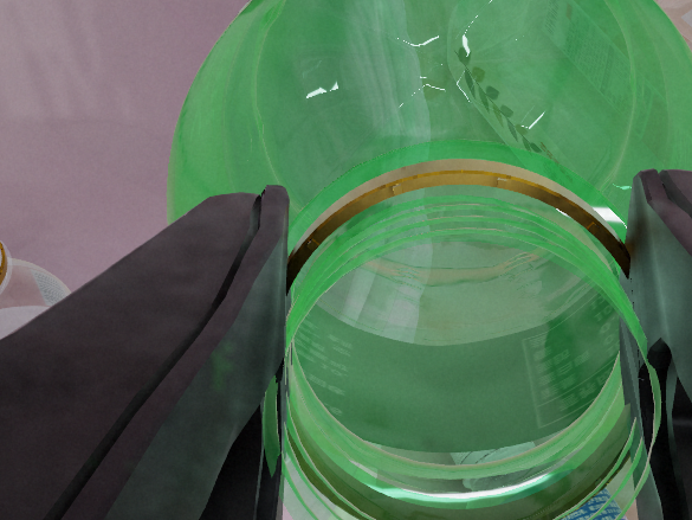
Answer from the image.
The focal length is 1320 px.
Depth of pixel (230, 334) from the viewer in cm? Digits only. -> 6.7
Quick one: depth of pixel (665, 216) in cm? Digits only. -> 8.1
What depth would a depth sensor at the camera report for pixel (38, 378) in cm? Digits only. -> 5.9
